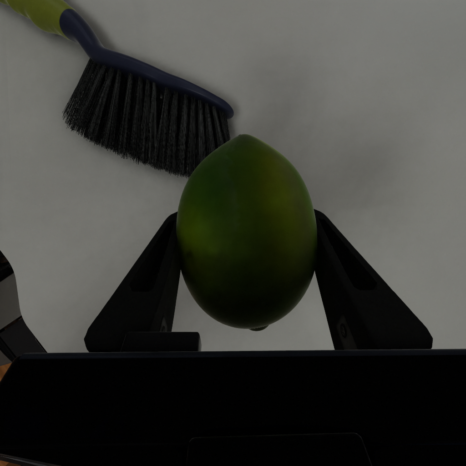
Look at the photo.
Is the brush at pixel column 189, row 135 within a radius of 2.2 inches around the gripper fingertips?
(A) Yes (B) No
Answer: B
